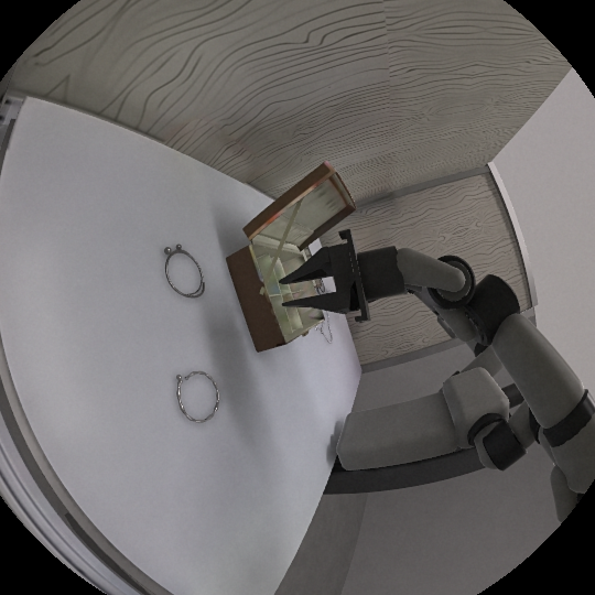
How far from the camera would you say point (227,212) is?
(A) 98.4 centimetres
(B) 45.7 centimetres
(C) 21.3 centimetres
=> (B) 45.7 centimetres
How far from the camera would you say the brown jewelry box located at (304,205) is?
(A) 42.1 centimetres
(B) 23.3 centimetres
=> (A) 42.1 centimetres
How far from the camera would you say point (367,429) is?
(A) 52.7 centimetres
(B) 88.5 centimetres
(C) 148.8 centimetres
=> (A) 52.7 centimetres
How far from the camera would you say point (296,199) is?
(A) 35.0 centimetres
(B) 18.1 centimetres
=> (A) 35.0 centimetres
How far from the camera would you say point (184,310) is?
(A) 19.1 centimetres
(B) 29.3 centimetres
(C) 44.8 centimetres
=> (B) 29.3 centimetres
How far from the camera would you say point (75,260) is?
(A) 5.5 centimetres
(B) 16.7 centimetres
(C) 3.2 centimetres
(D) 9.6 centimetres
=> (B) 16.7 centimetres
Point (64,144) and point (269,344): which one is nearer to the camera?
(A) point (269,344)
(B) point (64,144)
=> (B) point (64,144)
